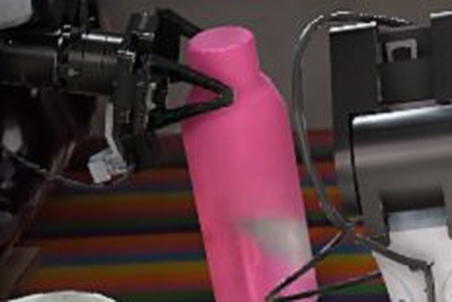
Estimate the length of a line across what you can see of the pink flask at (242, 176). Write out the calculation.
Actual span ≈ 9.4 cm
Endpoints: (192, 185), (297, 167)
Apparent span = √((297 - 192)² + (185 - 167)²) = 107 px
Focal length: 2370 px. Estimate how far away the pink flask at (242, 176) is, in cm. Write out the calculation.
Depth = focal length × actual span / apparent span = 2370 × 9.4 / 107 = 208.2 cm
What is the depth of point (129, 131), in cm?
210.8
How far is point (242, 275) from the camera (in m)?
2.124
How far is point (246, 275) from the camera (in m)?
2.123
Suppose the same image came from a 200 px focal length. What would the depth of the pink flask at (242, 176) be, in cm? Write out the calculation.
Depth = focal length × actual span / apparent span = 200 × 9.4 / 107 = 17.6 cm
